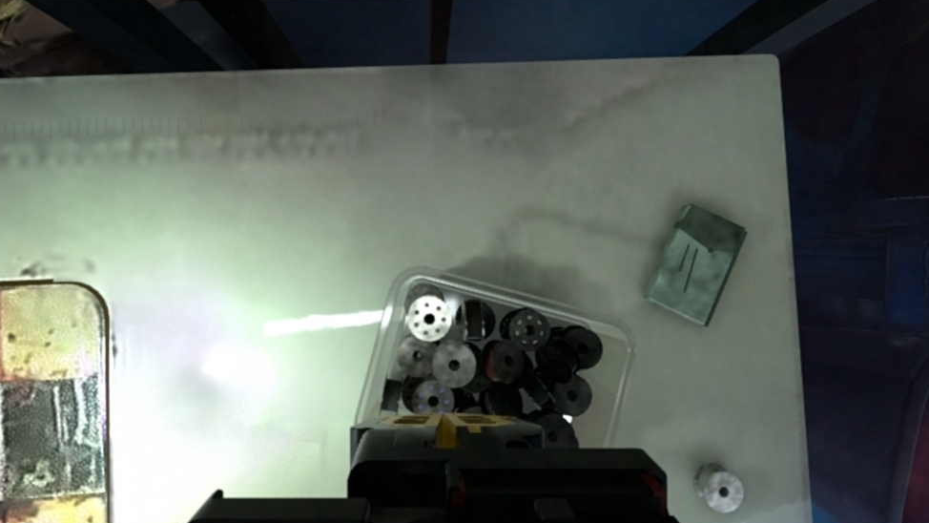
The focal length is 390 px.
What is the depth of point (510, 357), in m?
0.19
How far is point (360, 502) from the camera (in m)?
0.08
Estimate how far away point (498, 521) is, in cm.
7.9
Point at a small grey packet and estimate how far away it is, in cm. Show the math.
Pixel: (691, 253)
Endpoints: (675, 312), (717, 214)
Apparent size = √((717 − 675)² + (312 − 214)²) = 107 px
True size ≈ 5.9 cm
Depth = focal length × true size / apparent size = 390 × 5.9 / 107 = 21.5 cm
